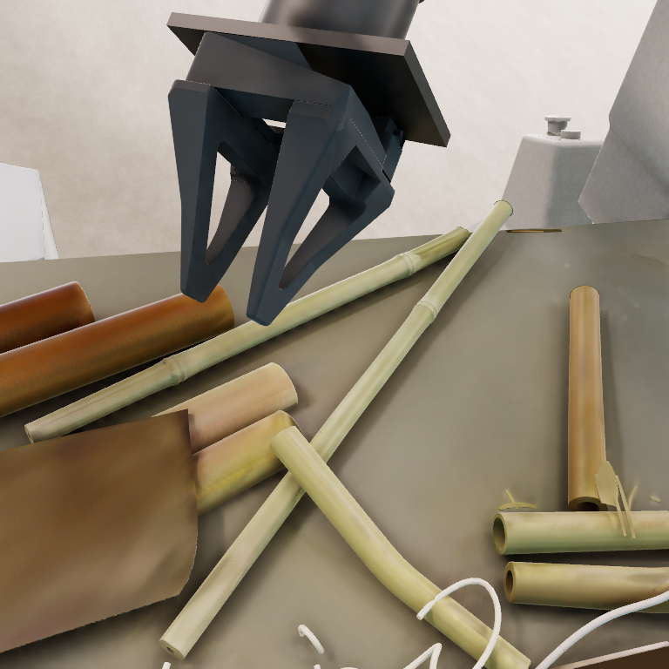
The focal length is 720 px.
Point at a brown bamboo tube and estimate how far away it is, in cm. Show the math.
Position in the image: (74, 352)
Opposite edges: (100, 320), (120, 371)
Apparent size = √((120 − 100)² + (371 − 320)²) = 55 px
True size ≈ 3.4 cm
Depth = focal length × true size / apparent size = 720 × 3.4 / 55 = 44.5 cm
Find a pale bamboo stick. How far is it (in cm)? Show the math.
Position in the image: (322, 486)
Opposite edges: (276, 435), (426, 603)
Apparent size = √((426 − 276)² + (603 − 435)²) = 225 px
True size ≈ 11.7 cm
Depth = focal length × true size / apparent size = 720 × 11.7 / 225 = 37.4 cm
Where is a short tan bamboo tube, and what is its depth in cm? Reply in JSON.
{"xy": [585, 368], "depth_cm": 48.2}
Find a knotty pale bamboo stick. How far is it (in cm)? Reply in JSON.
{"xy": [399, 267], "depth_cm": 54.3}
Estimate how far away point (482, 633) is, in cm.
35.3
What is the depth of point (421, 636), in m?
0.365
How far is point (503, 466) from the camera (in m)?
0.445
